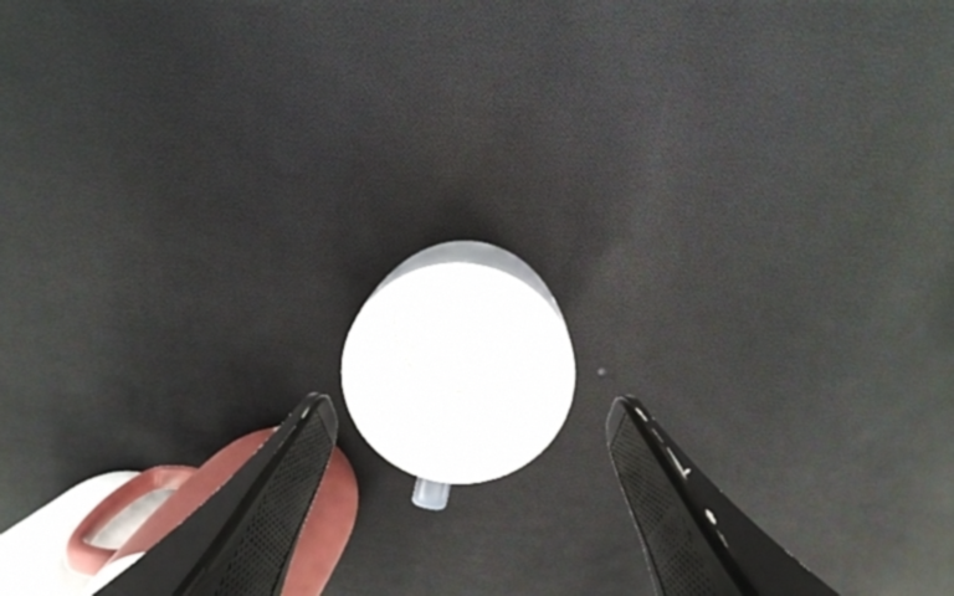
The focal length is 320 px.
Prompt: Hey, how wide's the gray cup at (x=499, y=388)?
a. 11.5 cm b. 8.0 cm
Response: b. 8.0 cm

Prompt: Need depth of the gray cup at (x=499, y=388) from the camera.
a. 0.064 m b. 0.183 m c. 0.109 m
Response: b. 0.183 m

